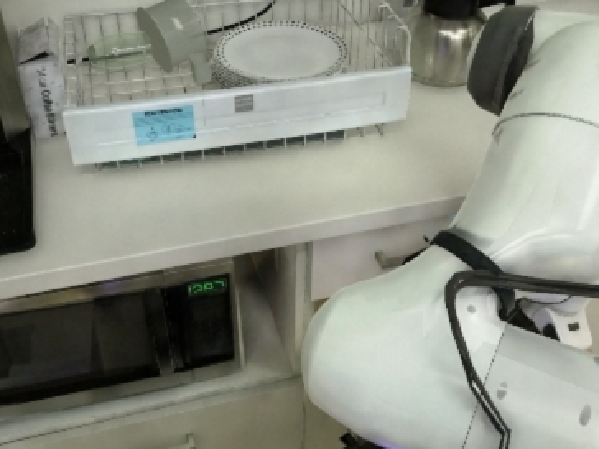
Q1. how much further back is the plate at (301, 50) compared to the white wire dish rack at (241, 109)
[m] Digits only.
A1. 0.29

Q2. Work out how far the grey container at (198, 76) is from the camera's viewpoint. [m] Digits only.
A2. 1.38

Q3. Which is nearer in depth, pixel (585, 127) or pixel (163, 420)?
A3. pixel (585, 127)

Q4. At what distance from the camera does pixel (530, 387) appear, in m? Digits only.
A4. 0.45

